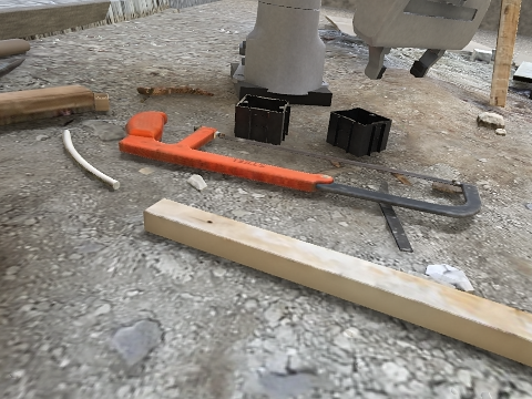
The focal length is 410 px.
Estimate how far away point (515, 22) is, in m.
0.799
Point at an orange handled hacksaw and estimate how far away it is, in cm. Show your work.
Location: (149, 130)
Edge pixels: (125, 128), (479, 210)
Apparent span = √((479 - 125)² + (210 - 128)²) = 363 px
Real span ≈ 41.2 cm
Depth = focal length · real span / apparent span = 410 · 41.2 / 363 = 46.5 cm
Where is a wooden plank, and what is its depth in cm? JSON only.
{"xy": [503, 61], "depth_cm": 81.7}
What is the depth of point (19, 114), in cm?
48.7
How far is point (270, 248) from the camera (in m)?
0.309
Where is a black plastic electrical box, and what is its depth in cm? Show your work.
Location: (351, 123)
Edge pixels: (329, 125), (387, 139)
Apparent span = √((387 - 329)² + (139 - 125)²) = 60 px
Real span ≈ 8.7 cm
Depth = focal length · real span / apparent span = 410 · 8.7 / 60 = 59.4 cm
